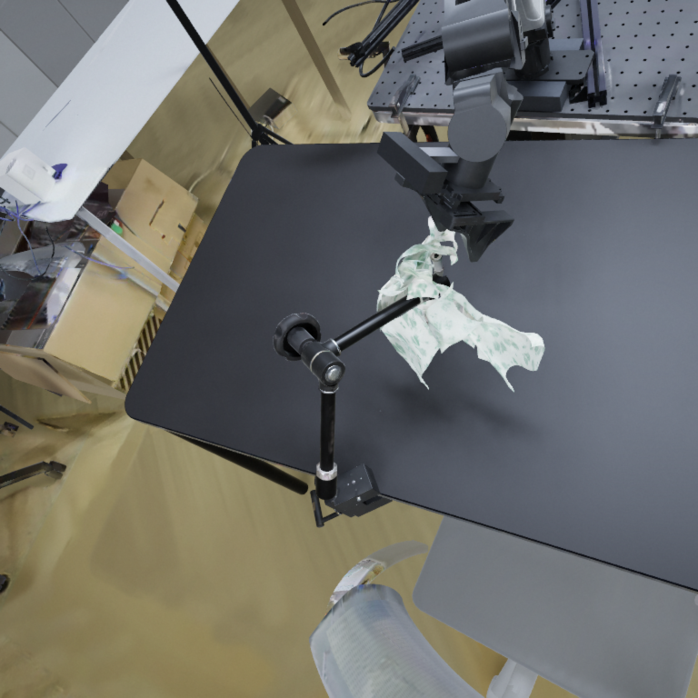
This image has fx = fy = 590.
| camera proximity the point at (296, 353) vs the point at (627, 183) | the point at (296, 353) |
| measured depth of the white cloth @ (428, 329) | 0.846 m |
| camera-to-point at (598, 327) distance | 0.882 m |
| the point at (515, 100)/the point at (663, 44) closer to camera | the point at (515, 100) |
